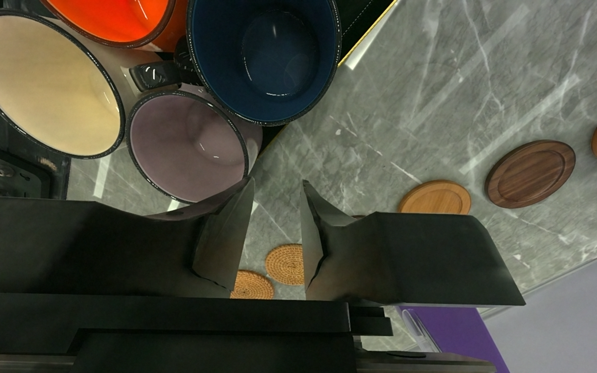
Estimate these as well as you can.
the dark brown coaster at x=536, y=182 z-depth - 25 centimetres.
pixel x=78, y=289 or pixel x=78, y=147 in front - Pixel x=78, y=289.
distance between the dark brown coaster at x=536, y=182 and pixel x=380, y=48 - 26 centimetres.
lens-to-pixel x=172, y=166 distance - 19 centimetres.
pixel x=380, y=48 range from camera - 19 centimetres.
